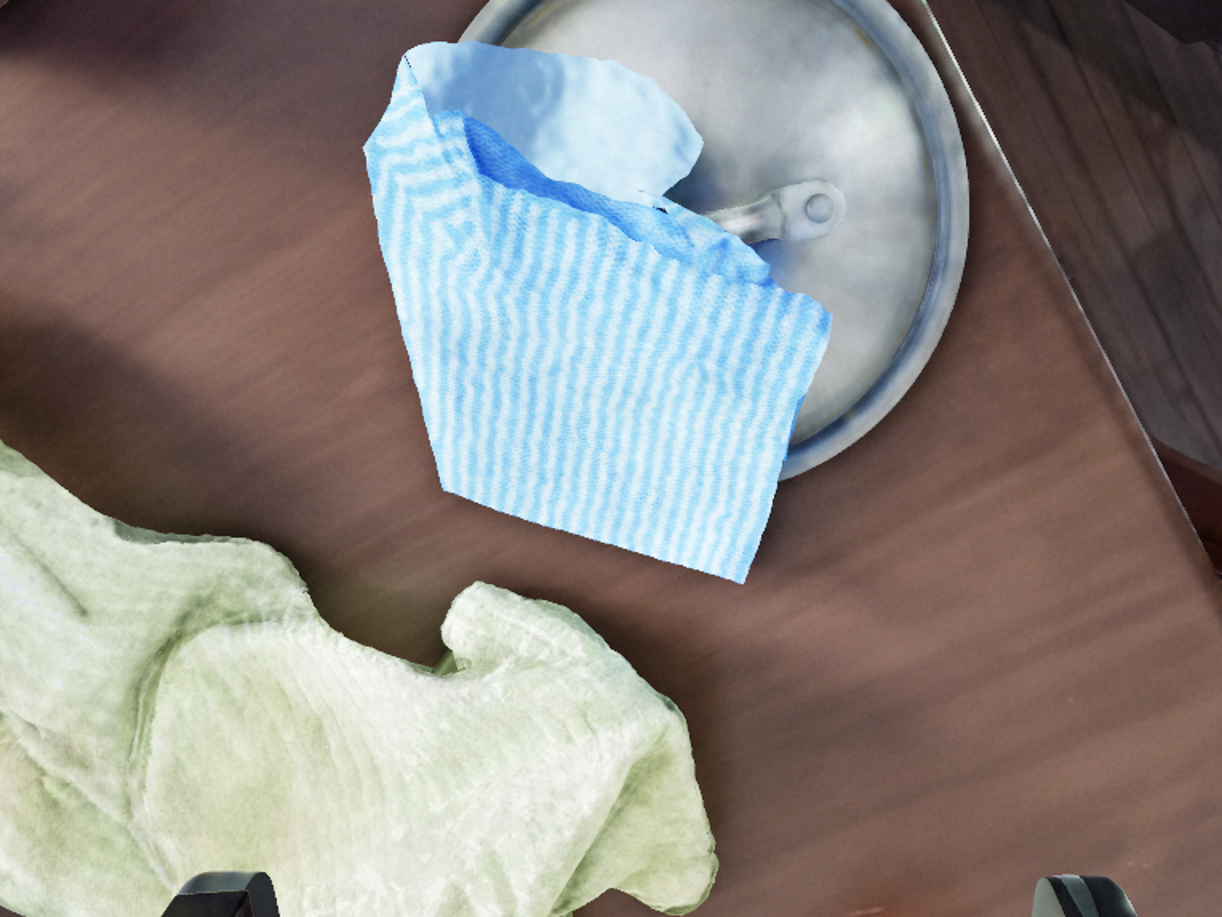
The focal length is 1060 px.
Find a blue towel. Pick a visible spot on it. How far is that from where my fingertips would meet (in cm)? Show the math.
Where the fingertips would meet: pixel (658, 904), depth ≈ 10.2 cm
Blue towel: pixel (678, 444), depth ≈ 37.4 cm
Forward = object depth - fingertip depth = 37.4 - 10.2 = 27.2 cm
Right of the fingertips ≈ -0.7 cm
Down from the fingertips ≈ -6.0 cm
Total distance = √(forward² + right² + down²) = √(27.2² + (-0.7)² + (-6.0)²) = 27.9 cm
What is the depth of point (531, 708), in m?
0.377
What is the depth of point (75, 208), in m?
0.391
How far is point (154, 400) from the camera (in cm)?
41.2
